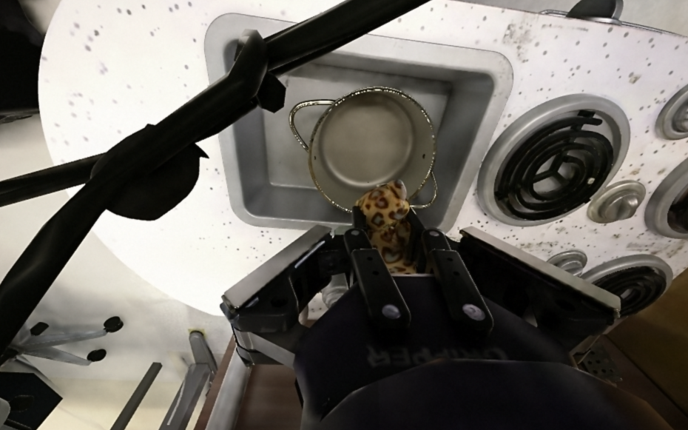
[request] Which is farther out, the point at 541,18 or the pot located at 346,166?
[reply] the pot located at 346,166
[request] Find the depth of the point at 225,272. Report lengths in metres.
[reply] approx. 0.309 m
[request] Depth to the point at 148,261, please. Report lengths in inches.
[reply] approx. 11.7 in
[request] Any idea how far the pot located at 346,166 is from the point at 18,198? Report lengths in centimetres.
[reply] approx. 27.5 cm
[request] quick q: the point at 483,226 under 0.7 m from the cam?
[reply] yes
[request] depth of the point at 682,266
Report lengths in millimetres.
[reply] approx. 319 mm
